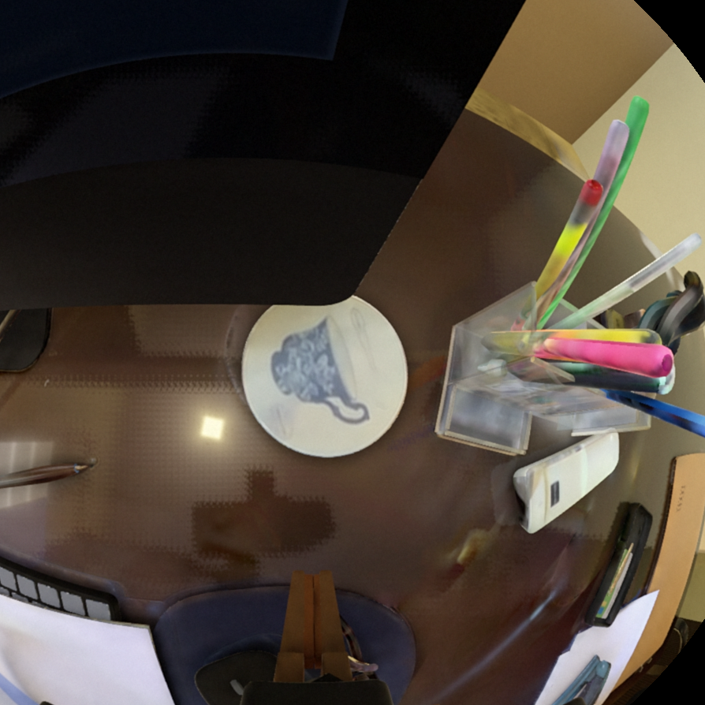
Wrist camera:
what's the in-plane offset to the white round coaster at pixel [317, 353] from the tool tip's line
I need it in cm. 0.4 cm to the right, then 5.7 cm up
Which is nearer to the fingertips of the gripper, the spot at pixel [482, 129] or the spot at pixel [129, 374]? The spot at pixel [129, 374]
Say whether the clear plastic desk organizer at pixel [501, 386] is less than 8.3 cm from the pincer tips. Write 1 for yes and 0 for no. 0
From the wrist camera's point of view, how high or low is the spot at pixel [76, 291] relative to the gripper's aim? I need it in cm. 10.5 cm up
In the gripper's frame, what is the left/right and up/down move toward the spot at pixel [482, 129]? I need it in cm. 20.7 cm to the right, then 28.6 cm up
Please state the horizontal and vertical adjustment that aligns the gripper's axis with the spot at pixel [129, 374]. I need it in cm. 10.7 cm to the left, then 4.9 cm up
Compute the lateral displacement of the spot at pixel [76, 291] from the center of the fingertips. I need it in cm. 8.2 cm to the left
